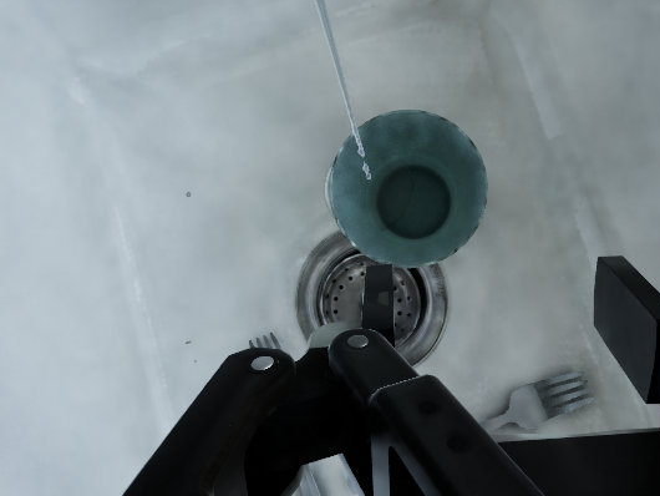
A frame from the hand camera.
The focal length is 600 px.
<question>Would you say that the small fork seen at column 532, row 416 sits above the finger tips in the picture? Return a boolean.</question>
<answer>False</answer>
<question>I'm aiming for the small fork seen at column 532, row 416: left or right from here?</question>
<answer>Right</answer>
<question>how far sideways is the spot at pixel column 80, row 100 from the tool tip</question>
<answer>Left 10.1 in</answer>
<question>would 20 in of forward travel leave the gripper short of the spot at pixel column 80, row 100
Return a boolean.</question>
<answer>False</answer>
